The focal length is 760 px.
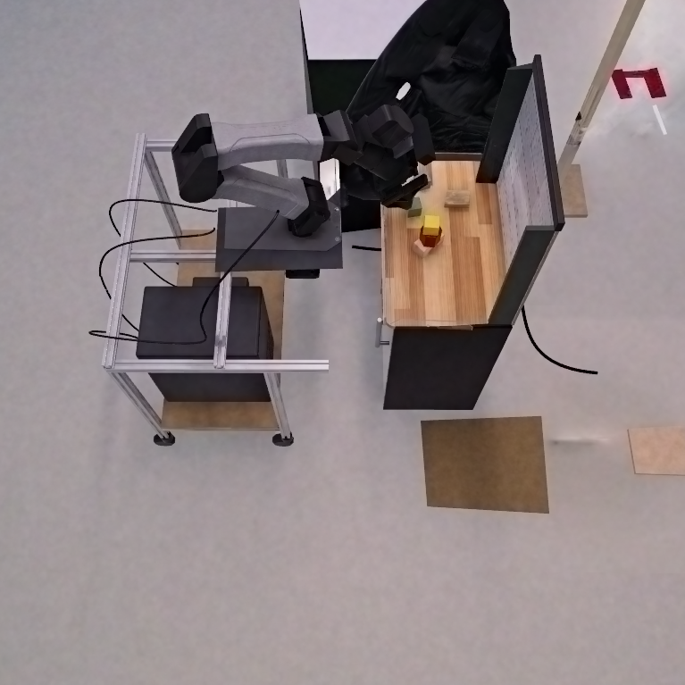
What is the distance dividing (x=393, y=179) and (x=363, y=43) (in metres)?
0.616

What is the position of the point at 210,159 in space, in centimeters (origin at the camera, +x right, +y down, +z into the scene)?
(-21.0, -29.0, 118.8)

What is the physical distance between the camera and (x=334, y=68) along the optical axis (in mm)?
1798

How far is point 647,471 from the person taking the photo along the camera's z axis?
1.902 m

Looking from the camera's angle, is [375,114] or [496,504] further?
[496,504]

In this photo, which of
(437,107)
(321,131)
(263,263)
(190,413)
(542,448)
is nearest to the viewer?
(321,131)

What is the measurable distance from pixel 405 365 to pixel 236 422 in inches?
16.74

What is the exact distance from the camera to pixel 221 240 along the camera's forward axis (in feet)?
4.936

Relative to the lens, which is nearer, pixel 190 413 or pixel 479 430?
pixel 190 413

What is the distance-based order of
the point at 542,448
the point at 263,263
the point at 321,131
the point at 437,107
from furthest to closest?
the point at 542,448 > the point at 437,107 > the point at 263,263 > the point at 321,131

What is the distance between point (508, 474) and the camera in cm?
190.7

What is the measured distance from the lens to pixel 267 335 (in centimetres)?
170.8

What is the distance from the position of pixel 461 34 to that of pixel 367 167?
65.1cm

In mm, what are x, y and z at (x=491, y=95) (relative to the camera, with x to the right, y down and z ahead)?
(343, -568, 1715)

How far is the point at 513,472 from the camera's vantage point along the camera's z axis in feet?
6.263

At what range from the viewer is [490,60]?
5.769ft

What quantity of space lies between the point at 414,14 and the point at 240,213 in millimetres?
738

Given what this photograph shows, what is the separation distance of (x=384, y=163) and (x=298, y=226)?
0.743ft

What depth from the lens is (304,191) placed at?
1.408 metres

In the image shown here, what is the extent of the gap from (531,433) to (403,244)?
68.6 cm

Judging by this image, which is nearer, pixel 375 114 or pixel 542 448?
pixel 375 114

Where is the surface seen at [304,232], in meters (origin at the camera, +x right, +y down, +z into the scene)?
(-0.075, -0.214, 1.467)

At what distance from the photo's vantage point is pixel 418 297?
150.6 cm
